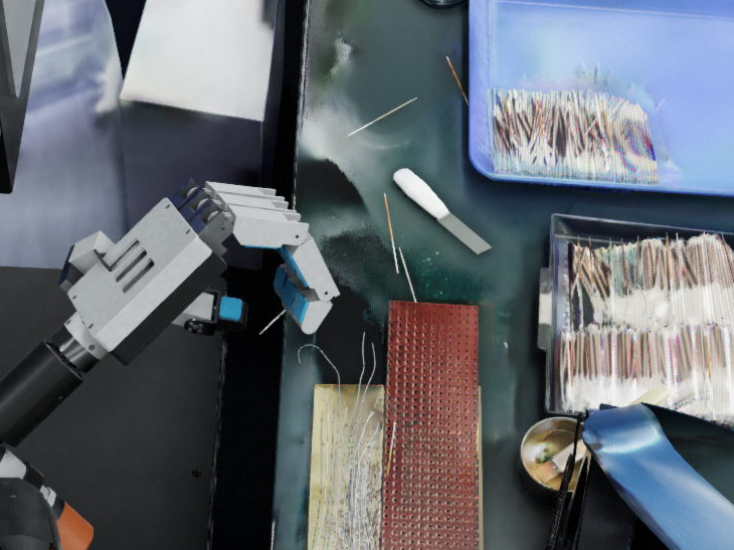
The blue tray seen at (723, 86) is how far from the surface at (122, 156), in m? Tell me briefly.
Around 0.98m, point to point.
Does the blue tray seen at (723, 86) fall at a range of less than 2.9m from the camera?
yes
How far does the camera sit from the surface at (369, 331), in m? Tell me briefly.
I'd estimate 1.59m.
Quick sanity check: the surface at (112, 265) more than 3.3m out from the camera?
no
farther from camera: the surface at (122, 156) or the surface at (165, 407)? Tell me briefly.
The surface at (122, 156) is the more distant one.
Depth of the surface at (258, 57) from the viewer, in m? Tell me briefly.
Roughly 2.38m.
